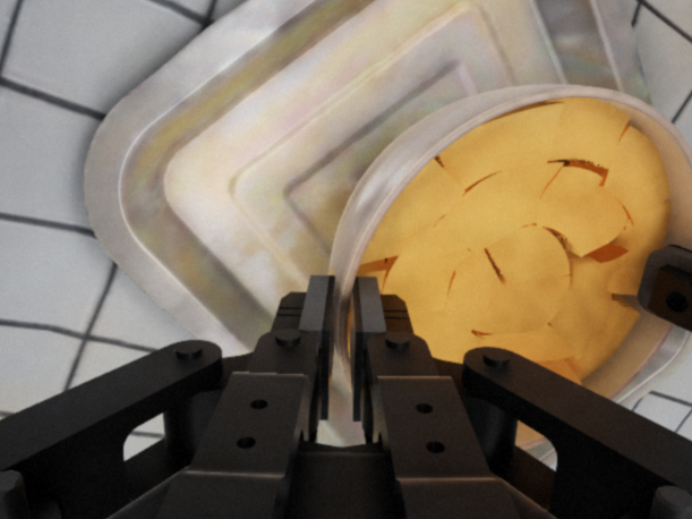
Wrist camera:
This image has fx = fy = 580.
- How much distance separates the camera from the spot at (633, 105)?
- 0.146 m
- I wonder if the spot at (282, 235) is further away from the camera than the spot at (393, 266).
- yes
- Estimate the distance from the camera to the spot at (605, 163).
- 0.157 m
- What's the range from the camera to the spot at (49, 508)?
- 0.081 m
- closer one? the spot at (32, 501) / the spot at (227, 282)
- the spot at (32, 501)
